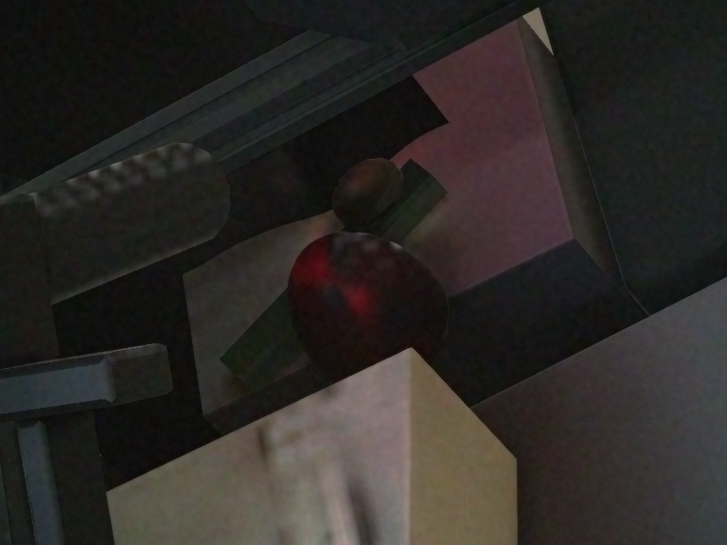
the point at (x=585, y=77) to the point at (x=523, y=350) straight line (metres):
0.11
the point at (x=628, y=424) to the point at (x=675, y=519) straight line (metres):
0.05
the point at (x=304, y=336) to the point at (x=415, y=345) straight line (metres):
0.04
